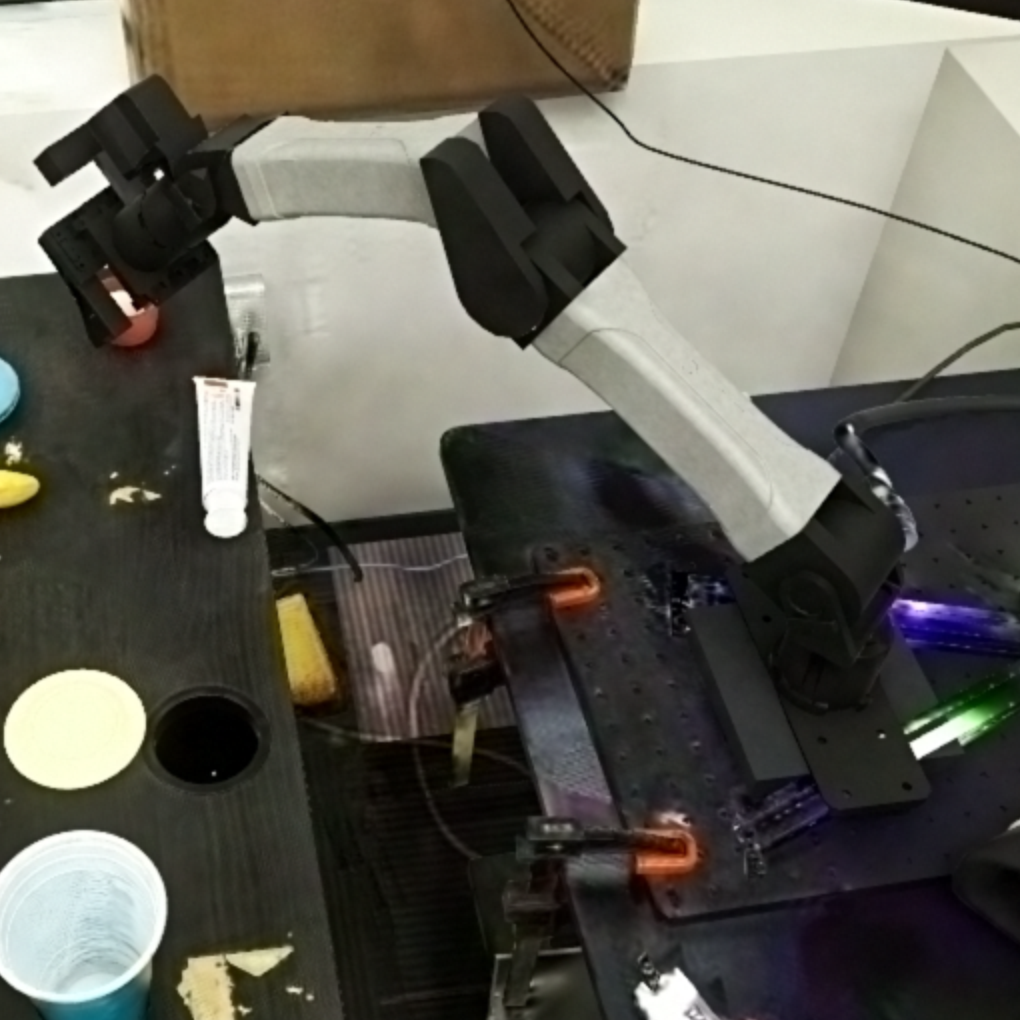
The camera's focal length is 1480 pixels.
[request] Planning a pinch grasp: is the yellow round disc at (105, 713) narrower than the 0.06 m finger gap?
[reply] No
[request] Now find how far the yellow round disc at (105, 713) is from the blue cup at (85, 971). Round it. Use a full sentence.
[reply] As the crow flies, the blue cup at (85, 971) to the yellow round disc at (105, 713) is 0.18 m.
